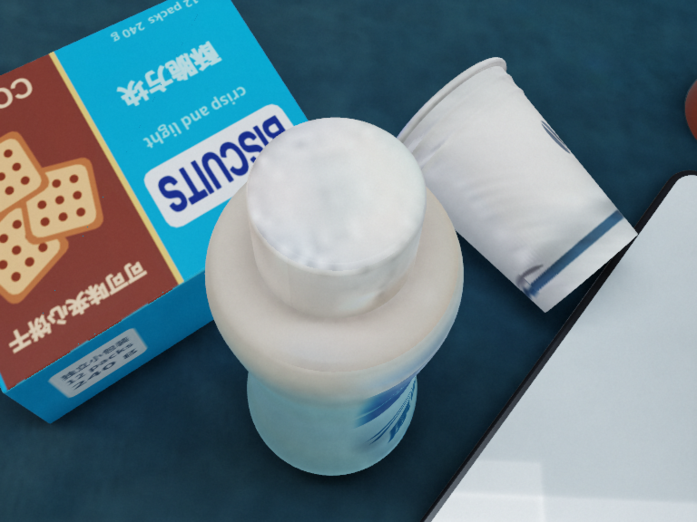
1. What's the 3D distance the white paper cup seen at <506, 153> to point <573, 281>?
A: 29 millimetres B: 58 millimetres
B: 58 millimetres
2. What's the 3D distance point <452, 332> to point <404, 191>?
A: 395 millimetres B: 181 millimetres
B: 181 millimetres
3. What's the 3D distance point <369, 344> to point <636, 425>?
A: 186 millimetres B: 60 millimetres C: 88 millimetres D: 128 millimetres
A: 186 millimetres
